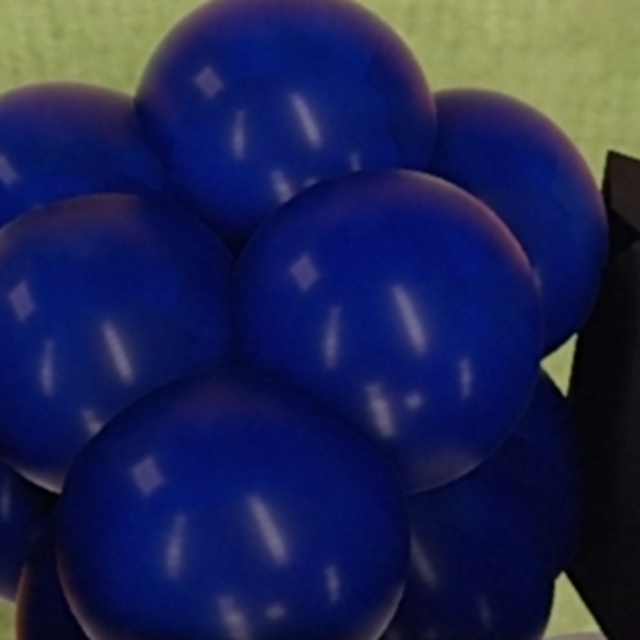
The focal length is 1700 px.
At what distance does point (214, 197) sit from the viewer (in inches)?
3.70

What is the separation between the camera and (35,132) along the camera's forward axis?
9.5 cm

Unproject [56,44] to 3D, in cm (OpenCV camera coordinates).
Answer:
(-2.5, -2.6, 15.8)

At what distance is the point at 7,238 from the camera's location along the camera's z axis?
9.2 cm

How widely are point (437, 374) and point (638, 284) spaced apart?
0.056 ft

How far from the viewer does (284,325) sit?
8.7cm

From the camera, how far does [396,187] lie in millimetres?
89

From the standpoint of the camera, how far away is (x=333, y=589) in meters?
0.083

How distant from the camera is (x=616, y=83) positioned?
0.542ft

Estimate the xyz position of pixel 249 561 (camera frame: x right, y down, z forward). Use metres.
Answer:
(-0.003, 0.011, 0.082)

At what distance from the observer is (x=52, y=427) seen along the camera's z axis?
0.088 meters

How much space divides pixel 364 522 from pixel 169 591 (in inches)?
0.39

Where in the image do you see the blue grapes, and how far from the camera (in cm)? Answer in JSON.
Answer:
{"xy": [403, 462], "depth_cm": 8.9}
